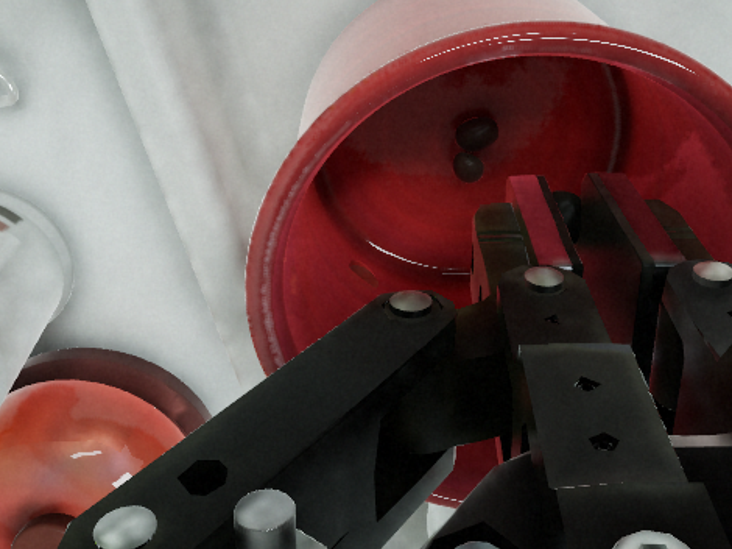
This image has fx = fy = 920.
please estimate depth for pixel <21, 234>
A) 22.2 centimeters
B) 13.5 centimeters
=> A
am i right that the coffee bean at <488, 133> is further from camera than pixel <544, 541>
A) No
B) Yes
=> B
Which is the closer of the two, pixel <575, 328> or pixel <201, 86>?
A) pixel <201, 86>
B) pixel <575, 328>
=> B
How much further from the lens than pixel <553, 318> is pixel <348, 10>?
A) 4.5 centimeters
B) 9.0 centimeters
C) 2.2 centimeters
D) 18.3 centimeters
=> B
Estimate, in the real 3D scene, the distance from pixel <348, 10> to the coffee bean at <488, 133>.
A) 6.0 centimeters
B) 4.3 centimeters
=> B
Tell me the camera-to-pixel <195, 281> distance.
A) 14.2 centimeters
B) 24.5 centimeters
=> B
